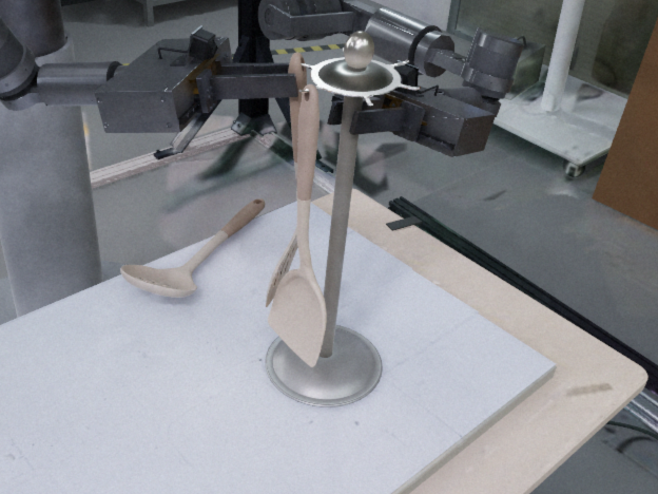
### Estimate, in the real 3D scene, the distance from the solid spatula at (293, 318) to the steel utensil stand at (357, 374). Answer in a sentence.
My estimate is 120 mm.

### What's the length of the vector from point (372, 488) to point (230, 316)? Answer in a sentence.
It's about 324 mm.

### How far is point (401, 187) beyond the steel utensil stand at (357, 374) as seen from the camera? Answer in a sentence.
Point (401, 187) sits 1619 mm further back.

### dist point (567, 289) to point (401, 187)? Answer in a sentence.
The distance is about 664 mm.

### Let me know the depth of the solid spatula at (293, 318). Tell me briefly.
About 916 mm from the camera.

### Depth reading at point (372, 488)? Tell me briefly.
Approximately 851 mm.

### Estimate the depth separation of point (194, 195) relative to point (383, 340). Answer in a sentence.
It's 1423 mm deeper.

